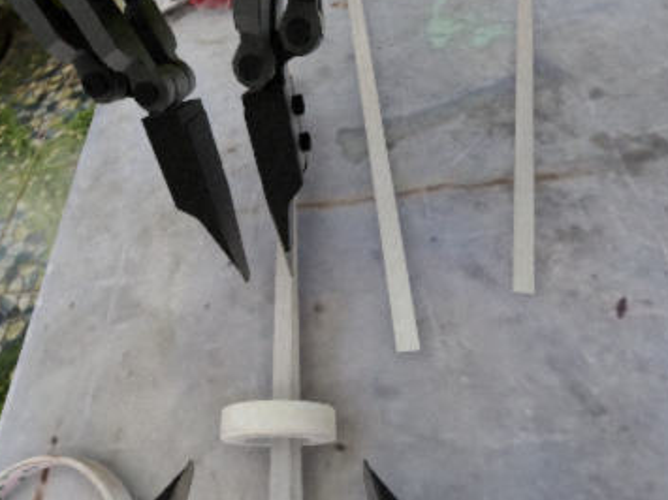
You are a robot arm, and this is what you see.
[request] Give the depth of the white strip at pixel x=525, y=76 relative to the camera.
A) 13.5 centimeters
B) 22.8 centimeters
[reply] B) 22.8 centimeters
[request] At what distance from the camera does the white tape roll at pixel x=317, y=420 appear?
A) 114.5 centimeters
B) 12.2 centimeters
C) 54.3 centimeters
D) 25.7 centimeters
[reply] B) 12.2 centimeters
[request] Compared with pixel x=377, y=171, is pixel x=162, y=160 closer to the camera?
A) Yes
B) No
[reply] A) Yes
[request] how far apart pixel x=174, y=170 and the white strip at pixel x=525, y=76
A) 5.9 centimeters
B) 13.1 centimeters
C) 8.8 centimeters
D) 19.6 centimeters
[reply] D) 19.6 centimeters
